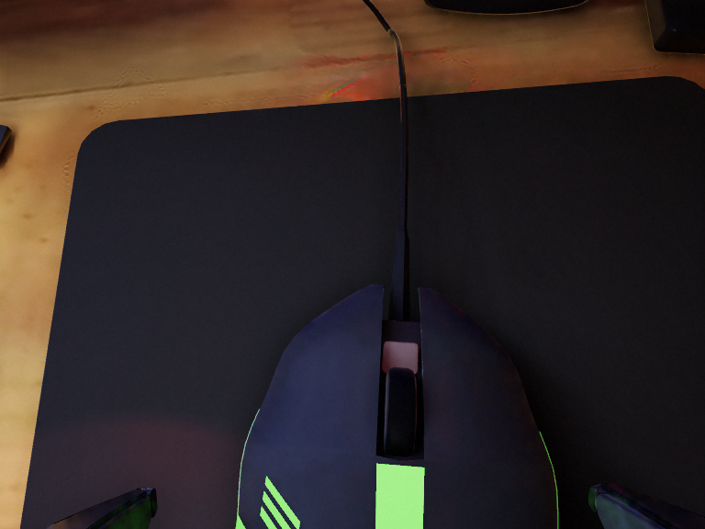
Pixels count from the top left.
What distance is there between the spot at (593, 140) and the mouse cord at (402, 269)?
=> Around 8.3 centimetres
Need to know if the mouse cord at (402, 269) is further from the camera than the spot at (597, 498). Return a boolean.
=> True
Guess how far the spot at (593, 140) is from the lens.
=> Around 15.7 centimetres
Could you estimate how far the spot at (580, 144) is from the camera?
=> Around 15.6 centimetres
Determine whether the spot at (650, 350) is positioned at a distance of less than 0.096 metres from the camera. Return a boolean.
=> False
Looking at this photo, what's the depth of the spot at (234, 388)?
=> Around 13.0 centimetres
